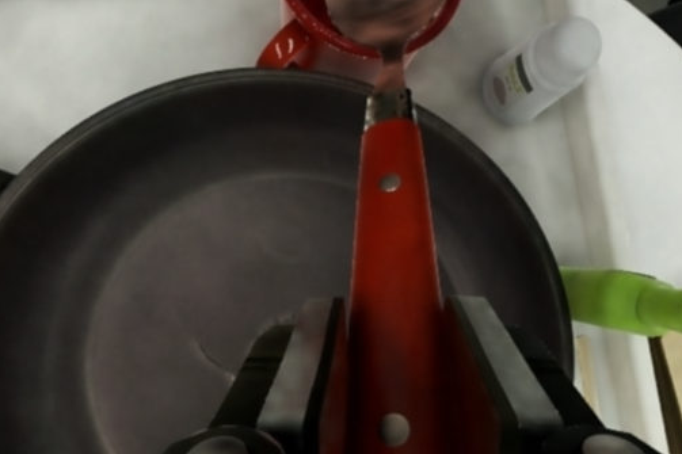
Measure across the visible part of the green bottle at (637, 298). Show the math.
Physical span ~ 3.1 cm
Edges: (631, 333), (643, 273)
Span in the image = sqrt((643 - 631)**2 + (333 - 273)**2) = 61 px
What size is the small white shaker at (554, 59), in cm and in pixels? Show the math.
Physical span ~ 7.6 cm
Edges: (488, 108), (597, 29)
Span in the image = sqrt((597 - 488)**2 + (108 - 29)**2) = 135 px
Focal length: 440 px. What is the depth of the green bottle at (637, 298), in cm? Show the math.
Distance = focal length * physical span / span in the image = 440 * 3.1 / 61 = 22.4 cm
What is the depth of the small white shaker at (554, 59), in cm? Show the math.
Distance = focal length * physical span / span in the image = 440 * 7.6 / 135 = 24.8 cm
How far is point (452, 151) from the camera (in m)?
0.240
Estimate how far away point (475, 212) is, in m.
0.267
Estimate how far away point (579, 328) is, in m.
0.316
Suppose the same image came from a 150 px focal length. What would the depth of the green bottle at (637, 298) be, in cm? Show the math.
Distance = focal length * physical span / span in the image = 150 * 3.1 / 61 = 7.6 cm
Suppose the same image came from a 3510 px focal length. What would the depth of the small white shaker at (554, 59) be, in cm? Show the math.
Distance = focal length * physical span / span in the image = 3510 * 7.6 / 135 = 197.6 cm
